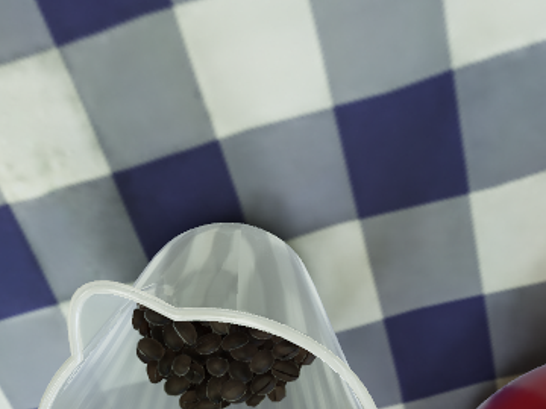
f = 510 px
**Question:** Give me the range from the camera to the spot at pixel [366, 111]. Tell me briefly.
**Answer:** 0.177 m.

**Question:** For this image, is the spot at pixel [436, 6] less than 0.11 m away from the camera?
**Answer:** No.

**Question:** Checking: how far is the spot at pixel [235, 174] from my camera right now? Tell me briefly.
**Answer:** That's 0.182 m.

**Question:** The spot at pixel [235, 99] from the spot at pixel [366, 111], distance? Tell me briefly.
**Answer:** Around 0.044 m, point to point.

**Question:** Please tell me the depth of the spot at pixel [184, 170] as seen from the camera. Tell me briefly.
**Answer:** Looks like 0.181 m.

